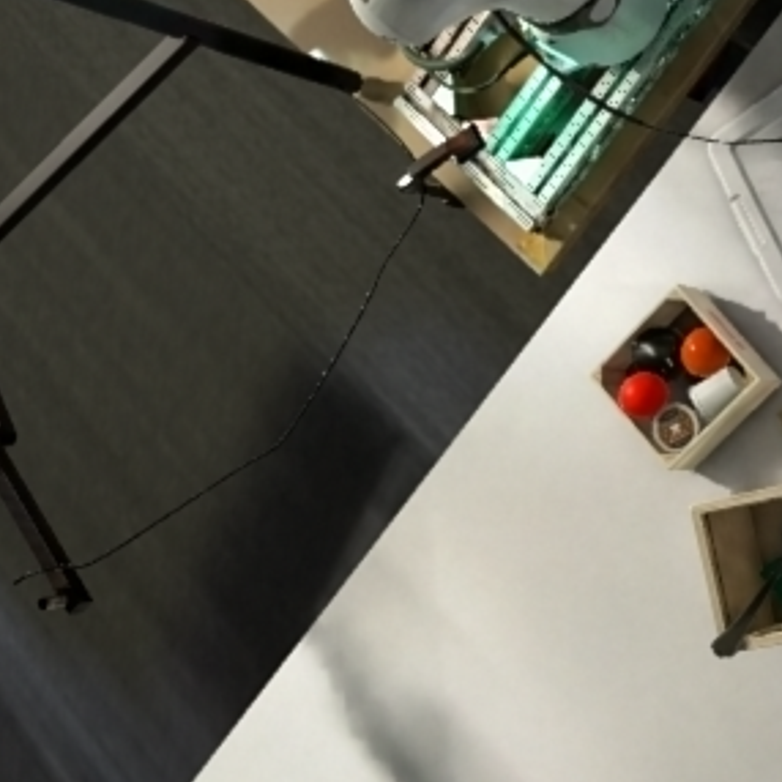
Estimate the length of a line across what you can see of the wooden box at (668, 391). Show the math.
Actual size ≈ 14.1 cm
Edges: (631, 429), (732, 328)
Size in the image = √((732 − 631)² + (429 − 328)²) = 143 px
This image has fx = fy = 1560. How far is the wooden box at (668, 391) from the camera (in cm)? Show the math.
Depth = focal length × actual size ÷ size in the image = 1560 × 14.1 ÷ 143 = 153.8 cm
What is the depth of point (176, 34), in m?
1.608
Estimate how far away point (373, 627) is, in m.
1.796
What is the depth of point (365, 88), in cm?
191.6
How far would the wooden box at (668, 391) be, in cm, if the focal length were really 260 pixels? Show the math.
Depth = focal length × actual size ÷ size in the image = 260 × 14.1 ÷ 143 = 25.6 cm
